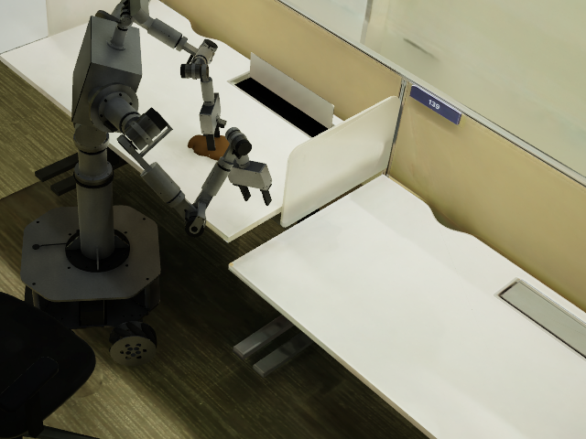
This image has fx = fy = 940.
### Give the depth of the blue number plate at (429, 103) relative to the camera. A rough figure will do. Say it as you would aloud.
Eleven feet

### Q: distance between the spot at (208, 102) and the grey cable hatch at (558, 315)? A rough figure will do. Say it as you would aloud.
Five feet

### From this vantage point, how far off is the grey cable hatch at (558, 315)? A rough figure will do. Say it as you would aloud.
Ten feet

### What distance separates the spot at (308, 96) from the camera? A rough figure will do. Say it as you would aloud.
Twelve feet

### Is the spot at (417, 92) in excess of 30 feet from the lens?
Nope

